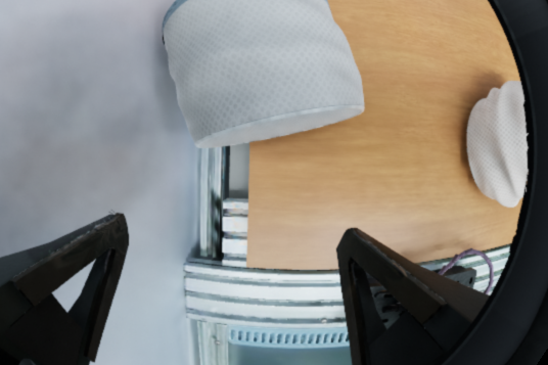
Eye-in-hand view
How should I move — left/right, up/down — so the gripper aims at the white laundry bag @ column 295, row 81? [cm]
right by 3.5 cm, up by 4.9 cm
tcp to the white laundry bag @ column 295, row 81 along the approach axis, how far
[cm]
7.7 cm
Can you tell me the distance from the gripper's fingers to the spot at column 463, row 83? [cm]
39.7 cm
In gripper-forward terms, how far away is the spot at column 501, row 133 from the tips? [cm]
11.2 cm
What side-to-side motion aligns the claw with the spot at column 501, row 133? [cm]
right by 32.0 cm
